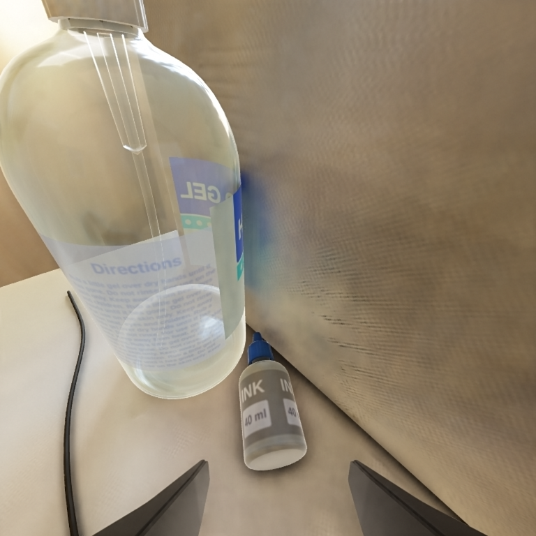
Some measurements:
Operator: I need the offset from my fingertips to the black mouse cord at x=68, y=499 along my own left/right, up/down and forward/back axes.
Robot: left 11.3 cm, then down 5.4 cm, then forward 2.0 cm
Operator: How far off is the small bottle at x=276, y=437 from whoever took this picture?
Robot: about 12.7 cm
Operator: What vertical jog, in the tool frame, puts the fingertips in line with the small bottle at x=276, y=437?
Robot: down 2.0 cm
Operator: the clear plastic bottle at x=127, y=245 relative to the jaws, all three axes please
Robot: left 5.7 cm, then up 8.6 cm, then forward 2.1 cm
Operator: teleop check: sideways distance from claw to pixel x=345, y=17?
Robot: right 2.0 cm
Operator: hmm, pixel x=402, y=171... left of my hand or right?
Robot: right
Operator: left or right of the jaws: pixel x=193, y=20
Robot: left
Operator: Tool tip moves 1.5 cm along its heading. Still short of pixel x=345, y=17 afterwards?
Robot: yes
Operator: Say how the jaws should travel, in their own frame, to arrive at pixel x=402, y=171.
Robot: right 4.1 cm, then up 11.1 cm, then forward 1.9 cm
